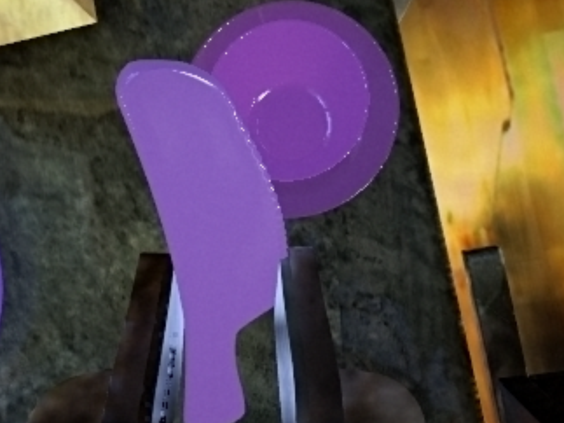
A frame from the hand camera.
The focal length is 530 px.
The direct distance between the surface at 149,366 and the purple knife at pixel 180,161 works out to 3cm.
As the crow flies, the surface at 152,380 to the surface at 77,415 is 1cm.
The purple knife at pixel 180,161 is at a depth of 7cm.
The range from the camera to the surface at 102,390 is 8cm.
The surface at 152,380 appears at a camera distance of 8cm.
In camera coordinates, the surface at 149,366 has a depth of 8cm.
